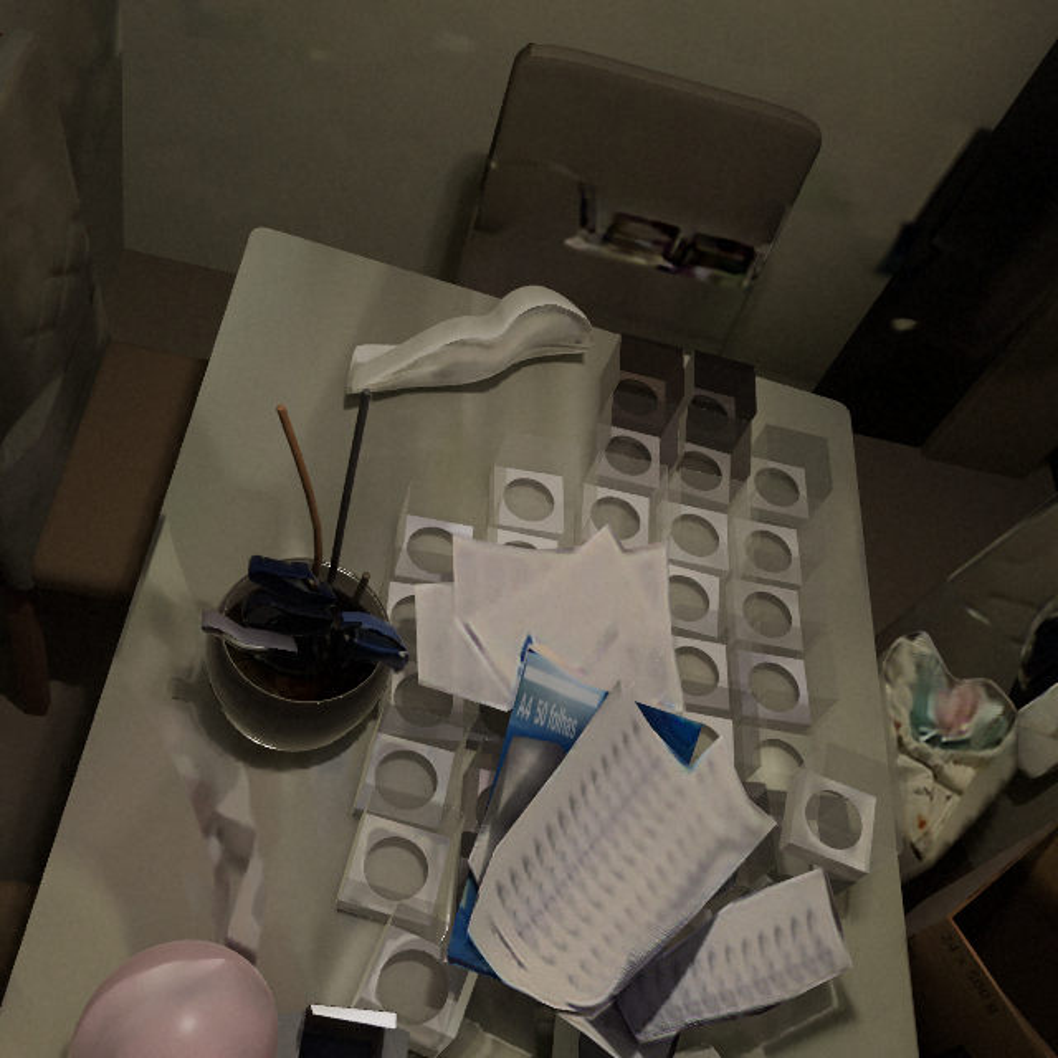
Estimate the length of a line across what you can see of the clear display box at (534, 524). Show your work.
Real span ≈ 9.9 cm
Endpoints: (491, 517), (573, 531)
Span in the image = √((573 − 491)² + (531 − 517)²) = 83 px
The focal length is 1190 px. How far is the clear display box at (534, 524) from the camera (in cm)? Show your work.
Depth = focal length × real span ÷ span in the image = 1190 × 9.9 ÷ 83 = 141.9 cm
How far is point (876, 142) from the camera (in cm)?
231.2
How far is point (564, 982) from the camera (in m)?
1.09
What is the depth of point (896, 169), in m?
2.36
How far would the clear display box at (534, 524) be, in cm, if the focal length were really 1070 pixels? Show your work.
Depth = focal length × real span ÷ span in the image = 1070 × 9.9 ÷ 83 = 127.6 cm
